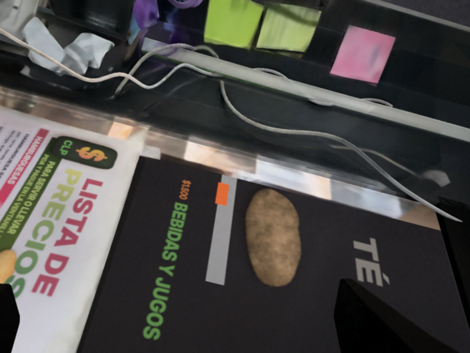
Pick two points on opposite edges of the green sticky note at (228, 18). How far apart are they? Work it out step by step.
Physical span ≈ 7.2 cm
Edge pixels: (207, 12), (256, 27)
Apparent span = √((256 − 207)² + (27 − 12)²) = 51 px
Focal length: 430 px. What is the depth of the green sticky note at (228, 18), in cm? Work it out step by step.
Distance from the camera = focal length × physical span ÷ apparent span = 430 × 7.2 ÷ 51 = 60.7 cm
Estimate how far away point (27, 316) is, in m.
0.380
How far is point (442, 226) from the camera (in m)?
0.576
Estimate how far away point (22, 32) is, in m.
0.545
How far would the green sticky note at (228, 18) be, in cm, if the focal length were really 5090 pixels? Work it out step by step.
Distance from the camera = focal length × physical span ÷ apparent span = 5090 × 7.2 ÷ 51 = 718.6 cm
